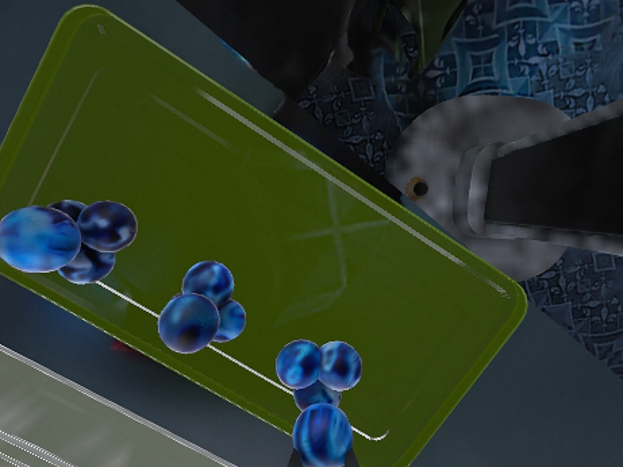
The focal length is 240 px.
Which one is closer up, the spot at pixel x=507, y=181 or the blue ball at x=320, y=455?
the blue ball at x=320, y=455
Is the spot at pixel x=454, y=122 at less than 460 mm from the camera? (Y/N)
N
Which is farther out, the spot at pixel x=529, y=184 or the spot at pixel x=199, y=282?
the spot at pixel x=529, y=184
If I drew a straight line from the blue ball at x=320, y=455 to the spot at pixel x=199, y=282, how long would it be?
95 mm
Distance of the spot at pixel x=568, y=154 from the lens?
351 mm
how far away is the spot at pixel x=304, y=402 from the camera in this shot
132 mm
